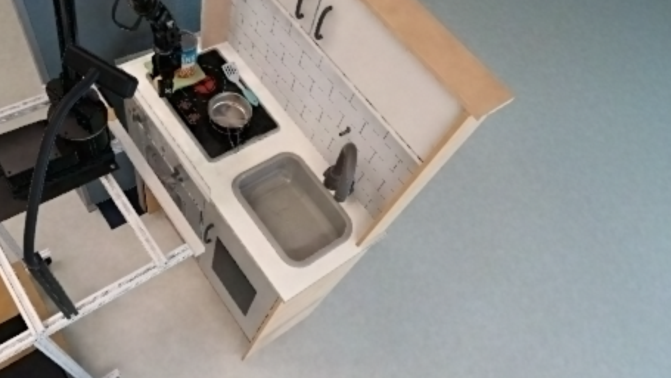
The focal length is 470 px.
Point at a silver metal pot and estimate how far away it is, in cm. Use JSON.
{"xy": [233, 111], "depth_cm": 106.9}
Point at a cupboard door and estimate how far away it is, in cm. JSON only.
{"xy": [353, 24], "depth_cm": 71.0}
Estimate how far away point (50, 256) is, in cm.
153.9
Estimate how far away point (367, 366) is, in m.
1.57
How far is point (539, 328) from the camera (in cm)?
174.6
